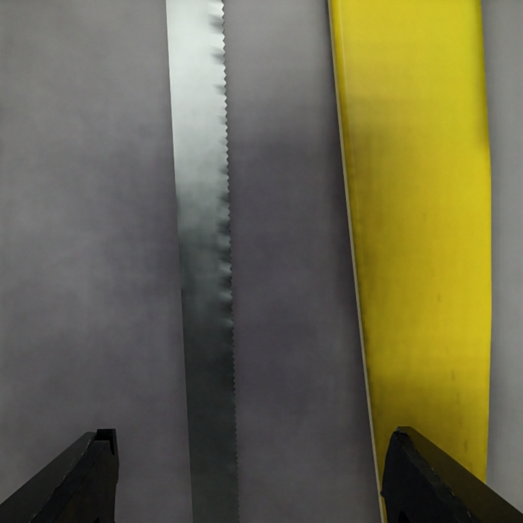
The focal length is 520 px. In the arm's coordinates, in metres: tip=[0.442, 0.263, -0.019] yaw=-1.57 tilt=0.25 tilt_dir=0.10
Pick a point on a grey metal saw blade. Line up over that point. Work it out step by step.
Grey metal saw blade: pixel (205, 280)
Where the gripper would land: (252, 383)
Offset right in the picture ≈ -0.011 m
Offset up in the picture ≈ 0.025 m
Picture right, in the arm's axes = (cos(yaw), sin(yaw)) = (cos(-1.57), sin(-1.57)) = (0.001, -1.000)
Picture up, in the arm's axes = (-sin(yaw), cos(yaw)) = (1.000, 0.001)
Move = offset right × picture right + offset up × picture up = -0.011 × (0.001, -1.000) + 0.025 × (1.000, 0.001) = (0.025, 0.011) m
New position = tip + move = (0.442, 0.263) + (0.025, 0.011) = (0.467, 0.274) m
Length of the move = √(0.025² + 0.011²) = 0.027 m
Already lined up (within 0.02 m)? 0.027 ≥ 0.02, so no
